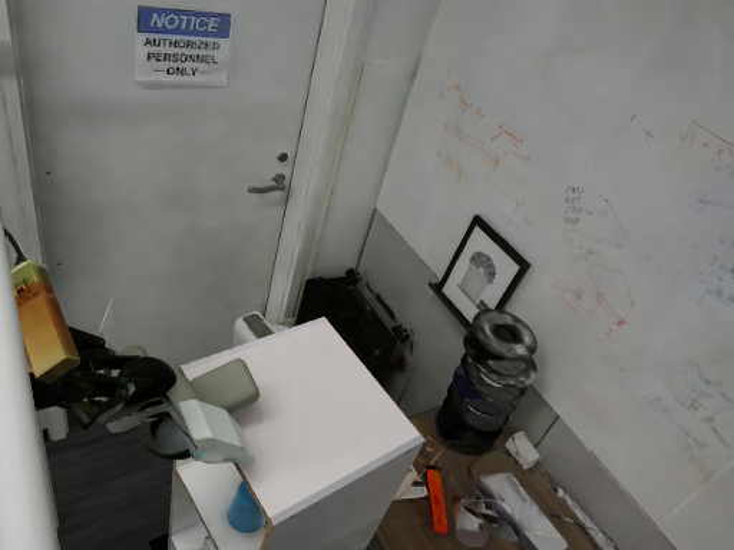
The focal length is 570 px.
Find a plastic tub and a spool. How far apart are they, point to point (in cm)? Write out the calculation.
Plastic tub: at (498, 487), depth ≈ 166.9 cm
Spool: at (506, 347), depth ≈ 159.4 cm
Difference in the image plane ≈ 42.1 cm
Depth difference = 166.9 - 159.4 = 7.5 cm
Distance = sqrt(difference in the image plane^2 + depth difference^2) = sqrt(42.1^2 + 7.5^2) = 42.8 cm
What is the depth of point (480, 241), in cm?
187.5
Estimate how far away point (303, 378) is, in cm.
98.9
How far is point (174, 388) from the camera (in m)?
0.764
